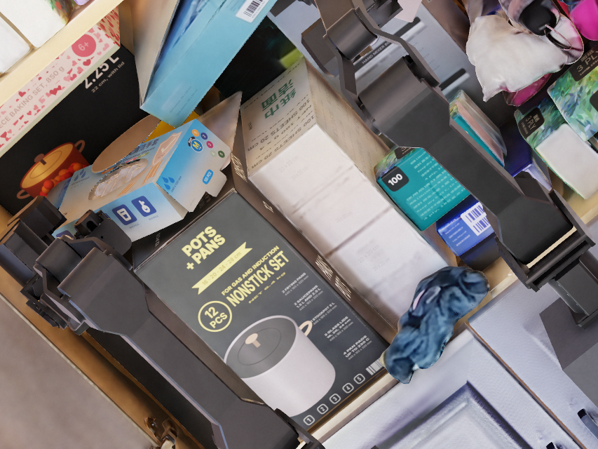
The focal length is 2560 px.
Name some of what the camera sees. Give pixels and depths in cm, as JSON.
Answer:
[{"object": "white bag", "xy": [503, 68], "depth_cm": 321.2}, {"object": "rectangular pack", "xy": [576, 171], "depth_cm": 320.7}]

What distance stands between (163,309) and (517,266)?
667 millimetres

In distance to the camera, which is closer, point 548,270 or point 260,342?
point 548,270

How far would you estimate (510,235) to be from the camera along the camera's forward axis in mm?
2725

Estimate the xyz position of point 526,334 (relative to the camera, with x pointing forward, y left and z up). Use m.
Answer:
(3.222, -0.287, -0.138)

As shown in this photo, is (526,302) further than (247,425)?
Yes

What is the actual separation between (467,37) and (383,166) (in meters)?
0.28

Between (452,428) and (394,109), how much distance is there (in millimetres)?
804

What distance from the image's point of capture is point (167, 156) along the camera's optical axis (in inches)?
124.47

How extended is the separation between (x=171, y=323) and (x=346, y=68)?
755 mm

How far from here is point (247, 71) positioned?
133.68 inches

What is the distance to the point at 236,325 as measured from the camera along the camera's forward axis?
10.545 feet

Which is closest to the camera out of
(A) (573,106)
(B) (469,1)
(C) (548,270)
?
(C) (548,270)

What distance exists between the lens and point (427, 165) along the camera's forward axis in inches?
126.37

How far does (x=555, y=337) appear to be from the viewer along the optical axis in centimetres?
279.4

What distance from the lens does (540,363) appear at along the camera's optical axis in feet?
10.63

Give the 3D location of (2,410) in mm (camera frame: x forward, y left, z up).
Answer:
(2982, 345, -217)

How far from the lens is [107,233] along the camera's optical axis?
3.12 m
